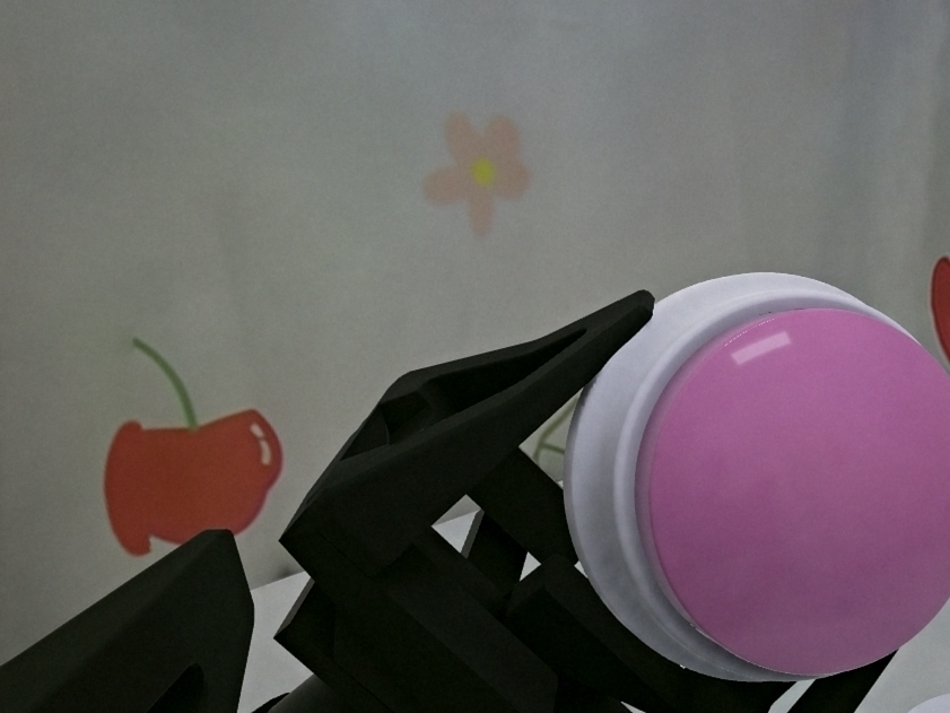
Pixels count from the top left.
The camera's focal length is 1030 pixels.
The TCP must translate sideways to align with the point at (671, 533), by 0.010 m to the right.
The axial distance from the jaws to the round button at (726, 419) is 0.067 m.
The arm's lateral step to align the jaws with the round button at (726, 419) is 0.020 m to the right.
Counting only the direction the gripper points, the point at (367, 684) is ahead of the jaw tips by 0.062 m.
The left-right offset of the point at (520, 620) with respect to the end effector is 0.023 m to the left.
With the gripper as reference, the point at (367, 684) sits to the left.
